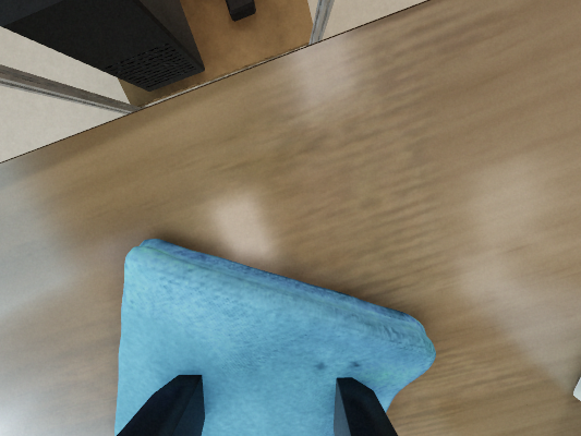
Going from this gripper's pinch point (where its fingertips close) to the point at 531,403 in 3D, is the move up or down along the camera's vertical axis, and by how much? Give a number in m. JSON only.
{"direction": "down", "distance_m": 0.017}

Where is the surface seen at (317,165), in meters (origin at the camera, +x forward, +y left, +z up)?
(0.064, -0.008, 0.016)

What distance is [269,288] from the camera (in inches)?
2.59

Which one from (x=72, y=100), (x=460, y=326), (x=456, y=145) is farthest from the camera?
(x=72, y=100)

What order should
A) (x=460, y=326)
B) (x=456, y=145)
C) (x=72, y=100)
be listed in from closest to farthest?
(x=456, y=145) < (x=460, y=326) < (x=72, y=100)

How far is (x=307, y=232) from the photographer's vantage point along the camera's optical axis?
2.77 inches

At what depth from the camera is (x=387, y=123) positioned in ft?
0.20

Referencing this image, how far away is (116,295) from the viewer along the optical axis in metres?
0.08

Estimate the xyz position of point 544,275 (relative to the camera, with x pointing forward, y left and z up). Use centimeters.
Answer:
(7.7, -9.2, -2.1)

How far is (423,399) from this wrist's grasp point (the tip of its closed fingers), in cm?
7.1

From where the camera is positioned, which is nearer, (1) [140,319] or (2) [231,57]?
(1) [140,319]

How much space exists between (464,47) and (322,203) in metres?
0.06

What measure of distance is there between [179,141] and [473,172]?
0.09 meters

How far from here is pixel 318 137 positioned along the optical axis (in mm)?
61

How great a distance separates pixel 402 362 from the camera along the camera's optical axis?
7.2 centimetres

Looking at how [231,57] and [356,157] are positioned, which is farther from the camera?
[231,57]

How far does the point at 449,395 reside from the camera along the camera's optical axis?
0.314ft

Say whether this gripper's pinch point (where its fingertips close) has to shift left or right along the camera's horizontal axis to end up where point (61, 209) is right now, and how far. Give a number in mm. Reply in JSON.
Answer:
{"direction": "left", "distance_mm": 65}

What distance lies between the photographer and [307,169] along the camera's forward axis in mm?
64

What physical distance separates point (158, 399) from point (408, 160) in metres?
0.11

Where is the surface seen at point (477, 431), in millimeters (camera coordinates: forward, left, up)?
(104, -92, -104)

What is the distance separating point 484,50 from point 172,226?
4.02 inches

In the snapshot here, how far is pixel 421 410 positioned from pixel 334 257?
0.301ft

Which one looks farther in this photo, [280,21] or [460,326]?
[280,21]

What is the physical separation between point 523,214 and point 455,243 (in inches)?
0.90

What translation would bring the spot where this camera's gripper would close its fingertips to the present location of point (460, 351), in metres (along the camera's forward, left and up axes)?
(0.006, -0.079, 0.014)

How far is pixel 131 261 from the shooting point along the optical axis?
60 millimetres
